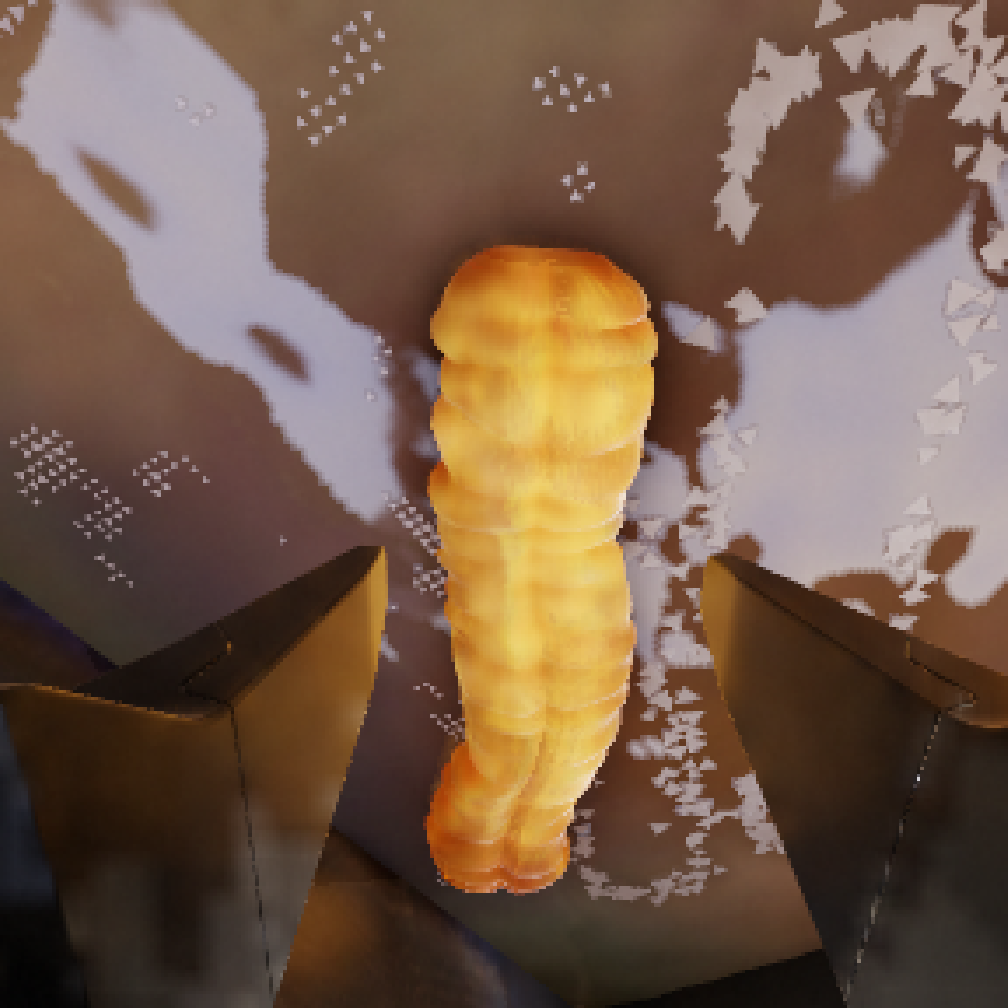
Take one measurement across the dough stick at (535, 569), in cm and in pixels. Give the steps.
Real size ~ 4.2 cm
Edge pixels: (444, 567), (625, 571)
Apparent size = sqrt((625 - 444)**2 + (571 - 567)**2) = 181 px
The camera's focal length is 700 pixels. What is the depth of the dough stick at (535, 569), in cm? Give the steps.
Depth = focal length * real size / apparent size = 700 * 4.2 / 181 = 16.2 cm
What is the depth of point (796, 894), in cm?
25.7
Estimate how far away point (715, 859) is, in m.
0.24
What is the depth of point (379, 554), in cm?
10.2
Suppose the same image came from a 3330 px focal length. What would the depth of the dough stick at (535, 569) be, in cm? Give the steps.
Depth = focal length * real size / apparent size = 3330 * 4.2 / 181 = 77.3 cm
